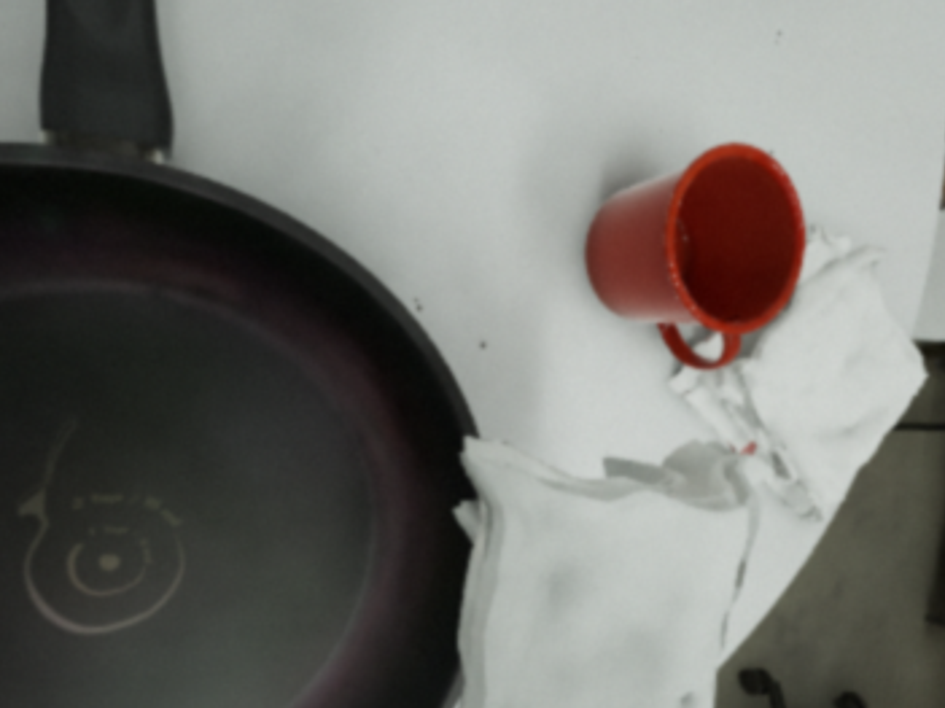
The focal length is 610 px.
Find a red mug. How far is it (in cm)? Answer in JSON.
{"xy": [663, 254], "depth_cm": 28.9}
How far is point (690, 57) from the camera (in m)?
0.372
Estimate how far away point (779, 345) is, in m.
0.390
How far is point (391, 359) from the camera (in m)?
0.274
